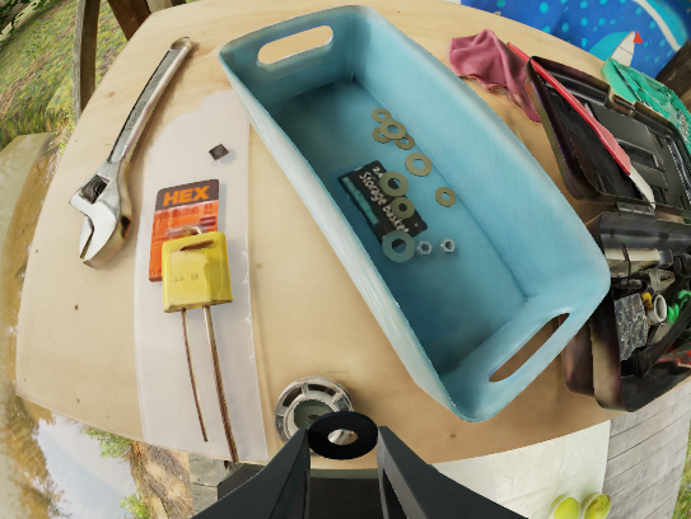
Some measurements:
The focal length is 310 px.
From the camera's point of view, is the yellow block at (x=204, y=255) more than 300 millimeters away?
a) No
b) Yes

a

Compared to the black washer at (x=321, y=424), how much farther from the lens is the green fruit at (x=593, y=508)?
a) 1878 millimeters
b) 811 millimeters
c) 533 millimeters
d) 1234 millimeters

c

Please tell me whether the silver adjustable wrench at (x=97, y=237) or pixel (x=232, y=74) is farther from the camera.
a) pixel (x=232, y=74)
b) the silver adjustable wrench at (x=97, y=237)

b

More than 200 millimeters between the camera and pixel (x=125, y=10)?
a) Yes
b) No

a

